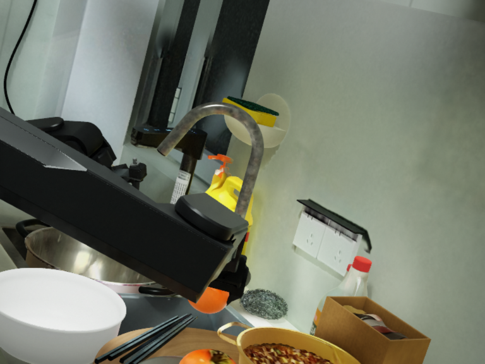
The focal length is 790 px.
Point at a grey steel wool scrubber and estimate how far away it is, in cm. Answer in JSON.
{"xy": [264, 307], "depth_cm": 153.4}
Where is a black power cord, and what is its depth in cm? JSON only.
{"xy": [7, 68], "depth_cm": 215.9}
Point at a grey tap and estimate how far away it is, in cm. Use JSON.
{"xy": [241, 201], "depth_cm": 159.4}
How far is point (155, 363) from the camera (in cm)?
103.4
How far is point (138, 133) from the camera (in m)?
1.650
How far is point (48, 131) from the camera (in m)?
1.473
